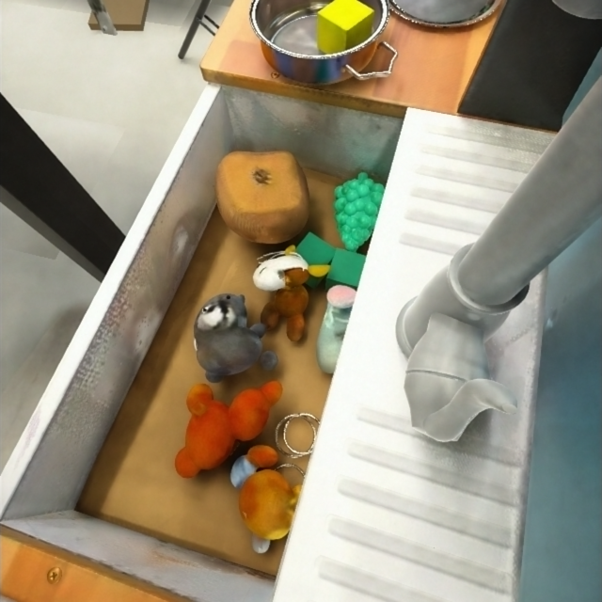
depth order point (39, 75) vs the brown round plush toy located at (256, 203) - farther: point (39, 75)
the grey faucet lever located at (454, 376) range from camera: 15.6 cm
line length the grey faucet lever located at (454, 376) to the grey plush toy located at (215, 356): 16.5 cm
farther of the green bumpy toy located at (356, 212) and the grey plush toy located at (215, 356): the green bumpy toy
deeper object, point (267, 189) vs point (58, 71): point (58, 71)
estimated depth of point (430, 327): 17.7 cm
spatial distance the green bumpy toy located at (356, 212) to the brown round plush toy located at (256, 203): 8.7 cm
